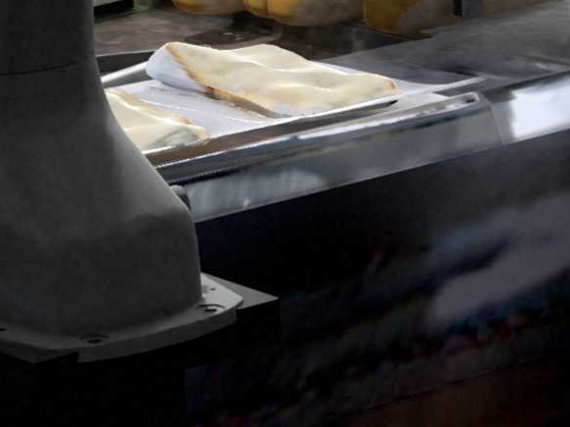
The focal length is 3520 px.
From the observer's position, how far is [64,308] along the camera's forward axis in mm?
1927

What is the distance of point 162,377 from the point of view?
204.6 cm

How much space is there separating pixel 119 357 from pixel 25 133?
5.47 inches

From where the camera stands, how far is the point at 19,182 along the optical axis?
6.389 feet

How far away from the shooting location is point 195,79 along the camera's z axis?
8.099 ft

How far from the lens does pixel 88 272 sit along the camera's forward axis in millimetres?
1928

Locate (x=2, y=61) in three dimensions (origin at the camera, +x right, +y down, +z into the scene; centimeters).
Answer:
(-15.7, -8.5, 196.1)

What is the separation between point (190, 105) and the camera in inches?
96.45

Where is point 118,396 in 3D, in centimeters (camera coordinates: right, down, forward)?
(-9.6, 10.5, 202.8)

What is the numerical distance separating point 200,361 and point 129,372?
5.0cm

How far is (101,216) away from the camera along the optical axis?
1.940m

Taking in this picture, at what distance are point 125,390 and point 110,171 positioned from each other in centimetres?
14.2

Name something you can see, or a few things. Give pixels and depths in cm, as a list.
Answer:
- white paper sheet [217, 131]: 237.7 cm

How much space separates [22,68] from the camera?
196.4cm
